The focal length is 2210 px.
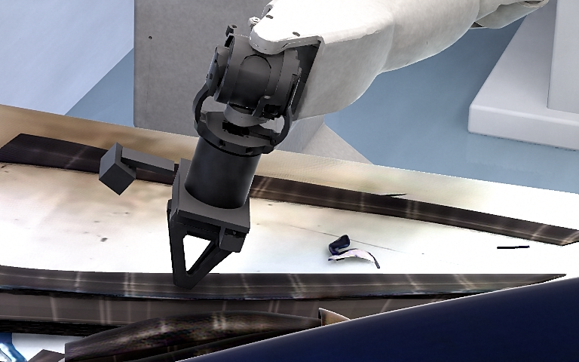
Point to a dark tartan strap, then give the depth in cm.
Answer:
[465,220], 220.7 cm

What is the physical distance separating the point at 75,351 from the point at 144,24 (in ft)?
2.946

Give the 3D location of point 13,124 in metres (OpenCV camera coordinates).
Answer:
(-0.297, -0.061, 2.377)

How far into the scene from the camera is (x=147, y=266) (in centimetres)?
210.5

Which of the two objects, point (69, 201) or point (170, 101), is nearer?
point (69, 201)

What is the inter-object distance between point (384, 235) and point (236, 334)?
1.304 ft

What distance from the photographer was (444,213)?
7.279 feet

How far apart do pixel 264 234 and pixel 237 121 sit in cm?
26.1

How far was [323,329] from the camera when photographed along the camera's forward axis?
165.6cm

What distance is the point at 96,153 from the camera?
7.591ft

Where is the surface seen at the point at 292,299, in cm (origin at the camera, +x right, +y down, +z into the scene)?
(0.3, 10.8, 201.5)

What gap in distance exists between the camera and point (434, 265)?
212.8 cm

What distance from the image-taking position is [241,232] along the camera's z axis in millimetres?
1942

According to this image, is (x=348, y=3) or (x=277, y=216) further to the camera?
(x=277, y=216)

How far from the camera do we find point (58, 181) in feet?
7.411

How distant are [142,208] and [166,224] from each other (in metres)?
0.041

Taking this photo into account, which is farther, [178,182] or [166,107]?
[166,107]

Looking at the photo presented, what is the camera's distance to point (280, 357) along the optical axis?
161.2cm
